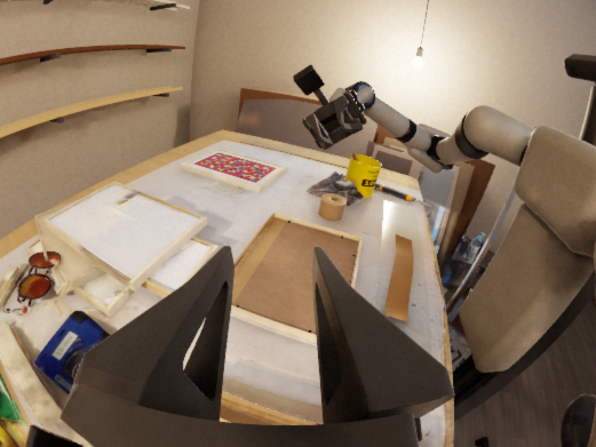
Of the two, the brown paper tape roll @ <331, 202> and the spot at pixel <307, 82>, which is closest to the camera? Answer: The spot at pixel <307, 82>, it seems.
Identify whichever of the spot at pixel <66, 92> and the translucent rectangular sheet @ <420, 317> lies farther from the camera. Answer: I'd go with the spot at pixel <66, 92>.
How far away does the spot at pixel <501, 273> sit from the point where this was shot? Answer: 14.9 inches from the camera.
